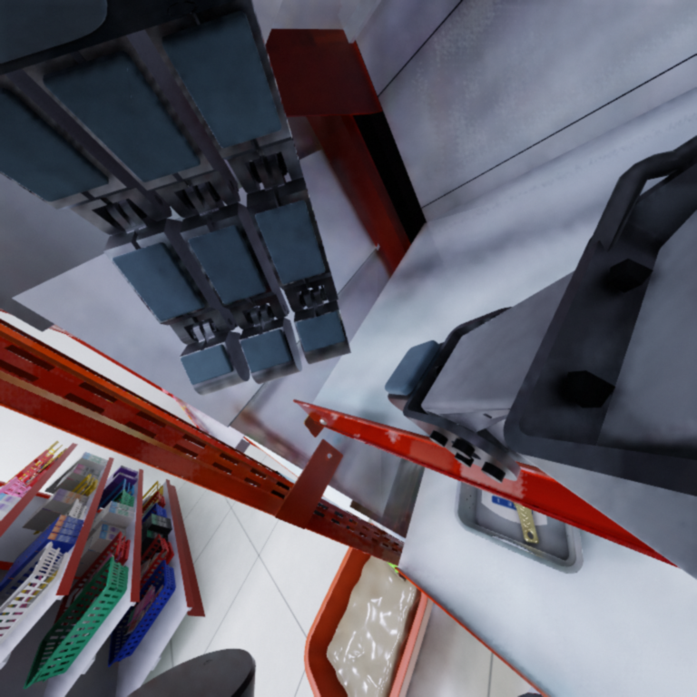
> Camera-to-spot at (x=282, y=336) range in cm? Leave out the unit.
11.0
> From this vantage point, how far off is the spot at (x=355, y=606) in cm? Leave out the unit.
80.9
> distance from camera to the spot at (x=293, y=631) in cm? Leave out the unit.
98.3
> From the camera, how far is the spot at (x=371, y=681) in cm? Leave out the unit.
66.2
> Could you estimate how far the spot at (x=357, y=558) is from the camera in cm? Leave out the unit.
90.6
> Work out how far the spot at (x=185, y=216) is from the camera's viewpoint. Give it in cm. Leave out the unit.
9.7
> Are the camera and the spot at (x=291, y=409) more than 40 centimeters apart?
no
